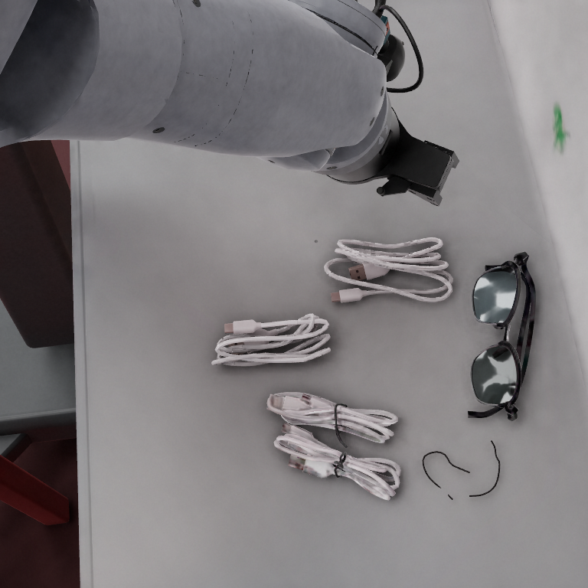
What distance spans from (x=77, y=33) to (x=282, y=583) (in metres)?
0.513

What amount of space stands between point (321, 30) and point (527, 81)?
1.415 ft

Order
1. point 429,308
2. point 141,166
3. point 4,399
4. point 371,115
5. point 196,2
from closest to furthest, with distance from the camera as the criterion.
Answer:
1. point 196,2
2. point 371,115
3. point 429,308
4. point 141,166
5. point 4,399

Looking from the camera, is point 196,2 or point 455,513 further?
point 455,513

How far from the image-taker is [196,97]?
542mm

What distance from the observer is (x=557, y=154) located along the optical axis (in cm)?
93.1

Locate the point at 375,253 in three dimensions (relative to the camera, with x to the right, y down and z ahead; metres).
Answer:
(0.067, -0.034, 0.986)

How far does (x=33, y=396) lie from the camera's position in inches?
62.13

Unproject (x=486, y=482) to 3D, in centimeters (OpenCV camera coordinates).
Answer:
(14.4, 14.1, 89.5)

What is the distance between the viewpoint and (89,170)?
104.1cm

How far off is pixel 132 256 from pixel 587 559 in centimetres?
43.3

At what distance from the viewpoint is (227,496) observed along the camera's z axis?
2.948 feet

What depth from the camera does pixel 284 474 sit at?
2.968ft

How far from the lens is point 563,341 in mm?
945

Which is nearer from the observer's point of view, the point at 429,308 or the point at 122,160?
the point at 429,308

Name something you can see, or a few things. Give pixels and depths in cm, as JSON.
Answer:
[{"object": "white cable", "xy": [378, 264], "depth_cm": 96.5}, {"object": "glasses", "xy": [502, 289], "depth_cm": 94.1}, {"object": "tied cable", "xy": [320, 453], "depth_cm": 89.6}]

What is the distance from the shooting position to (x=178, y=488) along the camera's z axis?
90.3 cm

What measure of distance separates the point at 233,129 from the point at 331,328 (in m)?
0.405
